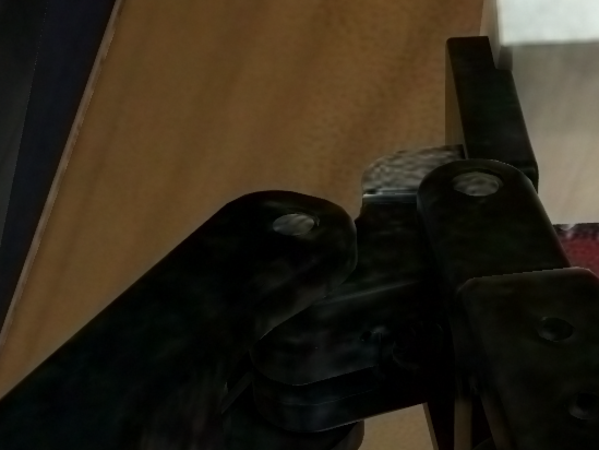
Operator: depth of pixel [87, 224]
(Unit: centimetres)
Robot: Estimated at 27.4 centimetres.
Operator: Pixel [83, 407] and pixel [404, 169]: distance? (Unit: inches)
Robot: I'd say 2.1 inches.
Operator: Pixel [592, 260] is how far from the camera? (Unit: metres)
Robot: It's roughly 0.278 metres from the lens.
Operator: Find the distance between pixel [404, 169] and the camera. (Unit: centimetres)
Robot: Its depth is about 13.8 centimetres.
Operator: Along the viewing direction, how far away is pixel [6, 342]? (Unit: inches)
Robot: Around 11.9 inches.
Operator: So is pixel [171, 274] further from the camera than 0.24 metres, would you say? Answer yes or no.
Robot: No.
